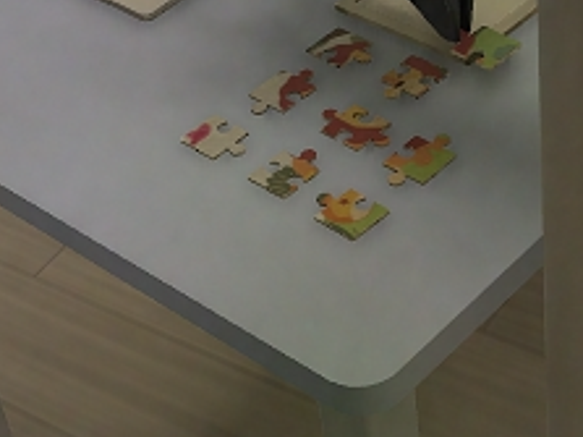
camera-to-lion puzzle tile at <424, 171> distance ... 0.89 m
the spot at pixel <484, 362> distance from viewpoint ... 1.77 m
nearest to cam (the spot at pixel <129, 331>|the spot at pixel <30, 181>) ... the spot at pixel <30, 181>
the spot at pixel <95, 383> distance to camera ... 1.81 m
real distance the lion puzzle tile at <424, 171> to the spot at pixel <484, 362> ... 0.91 m
